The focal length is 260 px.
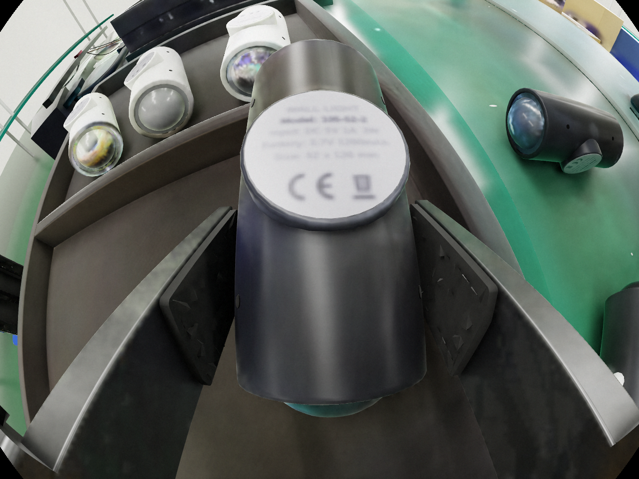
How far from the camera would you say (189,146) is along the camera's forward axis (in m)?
0.137

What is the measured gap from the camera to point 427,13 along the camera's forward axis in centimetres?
25.3

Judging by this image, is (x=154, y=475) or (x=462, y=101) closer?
(x=154, y=475)

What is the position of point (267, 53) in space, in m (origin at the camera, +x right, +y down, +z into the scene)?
(-0.033, -0.120, 0.138)

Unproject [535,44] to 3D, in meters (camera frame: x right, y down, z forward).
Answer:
(0.326, -0.294, 0.218)

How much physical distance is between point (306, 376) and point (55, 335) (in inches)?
9.14

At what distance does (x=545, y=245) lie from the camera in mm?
118

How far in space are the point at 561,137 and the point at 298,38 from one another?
25.3 centimetres

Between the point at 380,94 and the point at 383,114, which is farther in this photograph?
the point at 380,94

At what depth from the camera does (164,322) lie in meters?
0.037

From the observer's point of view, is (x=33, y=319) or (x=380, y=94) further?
(x=33, y=319)

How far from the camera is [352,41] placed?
156 millimetres

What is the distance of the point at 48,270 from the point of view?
0.483ft

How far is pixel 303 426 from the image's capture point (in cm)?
9.3

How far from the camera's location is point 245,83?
0.489 feet

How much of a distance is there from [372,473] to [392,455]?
0.013 metres

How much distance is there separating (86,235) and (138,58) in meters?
0.271

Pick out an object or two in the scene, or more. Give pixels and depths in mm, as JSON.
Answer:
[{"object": "black cylinder", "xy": [346, 172], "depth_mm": 49}, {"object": "white cylinder", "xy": [162, 91], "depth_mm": 143}]
